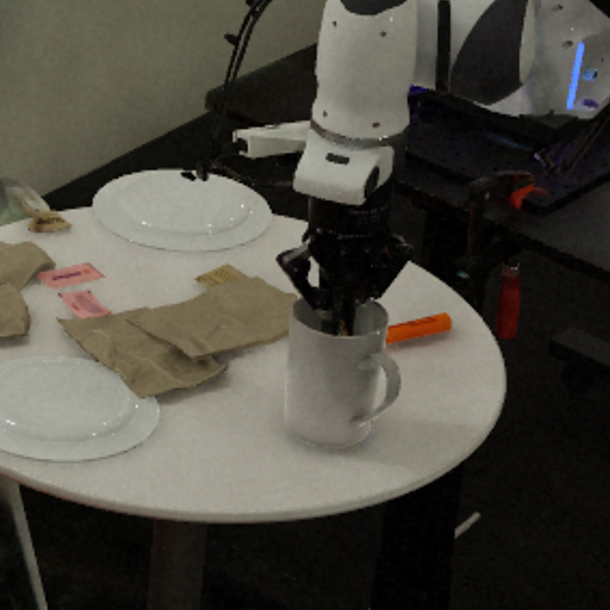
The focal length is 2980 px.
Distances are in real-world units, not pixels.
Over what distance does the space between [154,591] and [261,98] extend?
652 millimetres

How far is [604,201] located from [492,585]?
0.835m

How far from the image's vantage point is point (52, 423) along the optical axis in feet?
8.959

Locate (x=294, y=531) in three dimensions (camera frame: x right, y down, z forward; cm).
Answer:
(-1.4, 30.3, 399.3)

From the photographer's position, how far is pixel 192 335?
290.7 cm

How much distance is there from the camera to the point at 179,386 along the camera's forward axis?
2.823 meters

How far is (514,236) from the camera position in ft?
10.406

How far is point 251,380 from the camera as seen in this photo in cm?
286.5

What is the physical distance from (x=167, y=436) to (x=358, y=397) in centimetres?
18.2

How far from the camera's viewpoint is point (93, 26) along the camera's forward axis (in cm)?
451.2

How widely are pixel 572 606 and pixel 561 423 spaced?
0.458 meters

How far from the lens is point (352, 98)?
260.0 centimetres

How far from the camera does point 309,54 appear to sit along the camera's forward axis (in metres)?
3.513

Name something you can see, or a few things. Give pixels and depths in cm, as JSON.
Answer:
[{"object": "white mug", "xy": [322, 391], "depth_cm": 273.1}, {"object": "white plate", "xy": [46, 417], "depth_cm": 274.0}]

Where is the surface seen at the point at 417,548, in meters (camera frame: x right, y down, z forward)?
(0.132, 0.288, 3.526)
